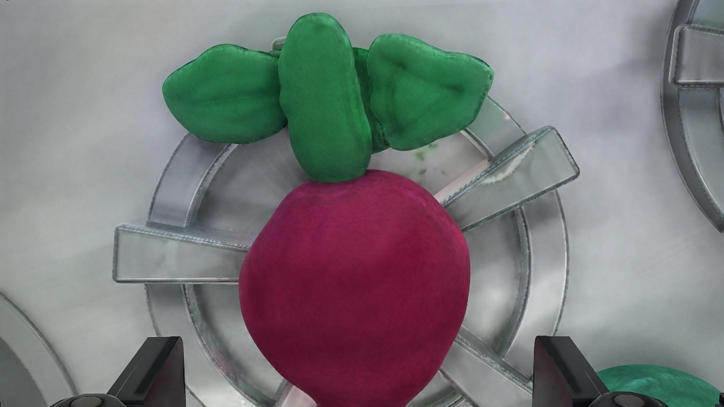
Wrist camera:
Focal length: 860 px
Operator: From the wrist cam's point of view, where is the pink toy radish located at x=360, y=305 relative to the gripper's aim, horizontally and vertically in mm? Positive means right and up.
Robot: +0, +11
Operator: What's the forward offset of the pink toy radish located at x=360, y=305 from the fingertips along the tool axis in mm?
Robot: 10
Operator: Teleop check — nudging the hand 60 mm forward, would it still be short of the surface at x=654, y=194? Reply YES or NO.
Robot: YES
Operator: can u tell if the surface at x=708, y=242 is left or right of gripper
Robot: right
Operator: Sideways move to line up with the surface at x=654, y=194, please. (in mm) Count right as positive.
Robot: +93
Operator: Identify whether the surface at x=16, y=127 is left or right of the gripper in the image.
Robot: left
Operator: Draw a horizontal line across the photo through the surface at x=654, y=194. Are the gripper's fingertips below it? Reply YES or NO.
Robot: YES
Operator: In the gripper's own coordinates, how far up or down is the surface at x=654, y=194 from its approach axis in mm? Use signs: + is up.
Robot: +25
